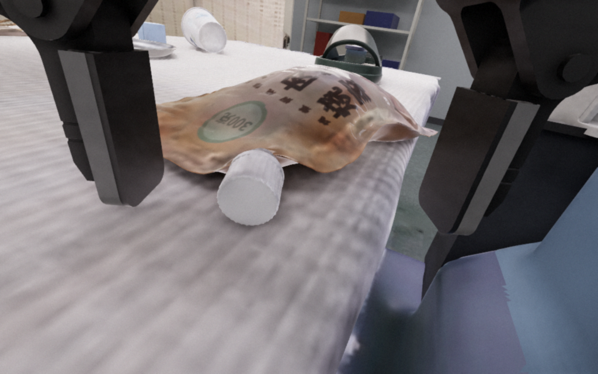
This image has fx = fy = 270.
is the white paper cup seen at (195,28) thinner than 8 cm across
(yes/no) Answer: No.
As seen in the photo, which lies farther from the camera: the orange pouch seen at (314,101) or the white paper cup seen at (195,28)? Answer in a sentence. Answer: The white paper cup is farther.
